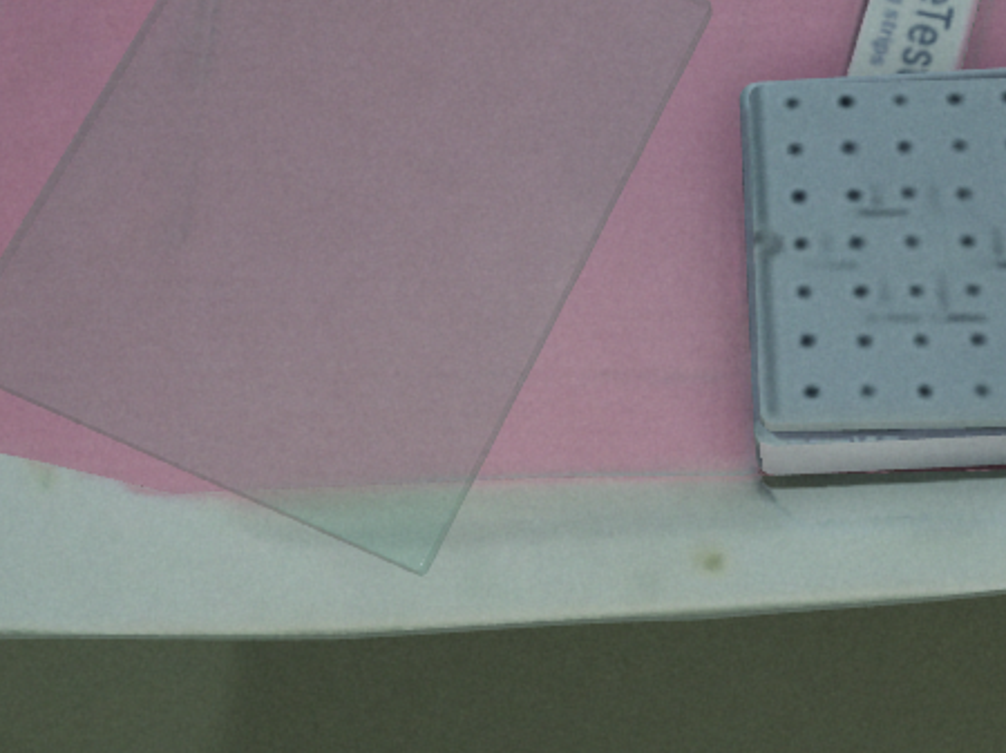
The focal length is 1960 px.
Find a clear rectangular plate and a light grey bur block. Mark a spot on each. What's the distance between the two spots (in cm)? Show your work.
Clear rectangular plate: pixel (412, 220), depth ≈ 32.6 cm
Light grey bur block: pixel (857, 345), depth ≈ 30.1 cm
Difference across the image ≈ 7.6 cm
Depth difference = 32.6 - 30.1 = 2.5 cm
Distance = √(difference across the image² + depth difference²) = √(7.6² + 2.5²) = 8.0 cm
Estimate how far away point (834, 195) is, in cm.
30.9
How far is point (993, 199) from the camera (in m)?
0.307
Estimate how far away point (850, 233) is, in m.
0.307
